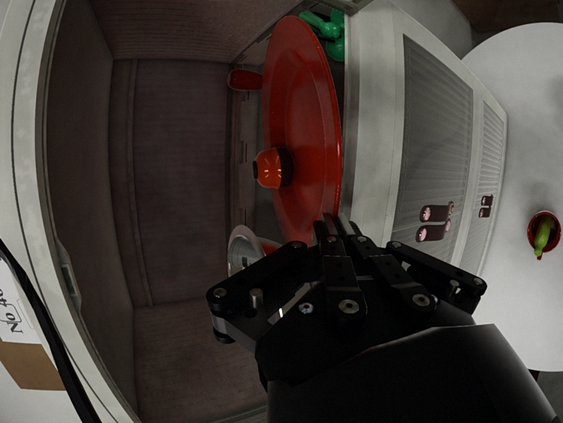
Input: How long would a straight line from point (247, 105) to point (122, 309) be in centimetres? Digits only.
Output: 39.4
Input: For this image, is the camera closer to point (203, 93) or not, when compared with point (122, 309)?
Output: no
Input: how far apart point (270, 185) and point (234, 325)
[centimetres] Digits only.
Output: 23.3
